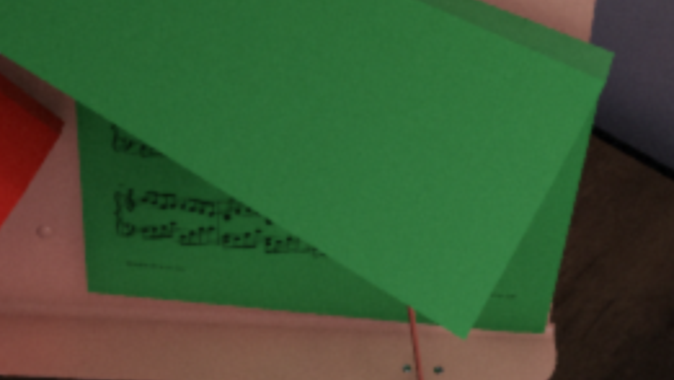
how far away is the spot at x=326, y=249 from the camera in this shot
~0.332 m.

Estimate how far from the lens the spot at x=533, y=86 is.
~0.353 m.

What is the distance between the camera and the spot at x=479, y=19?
~0.364 m.

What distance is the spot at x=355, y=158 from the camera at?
~0.338 m.

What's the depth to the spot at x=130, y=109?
~0.336 m.

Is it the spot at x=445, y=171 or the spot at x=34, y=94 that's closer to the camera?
The spot at x=445, y=171.

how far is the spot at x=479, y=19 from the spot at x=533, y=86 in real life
~0.032 m.

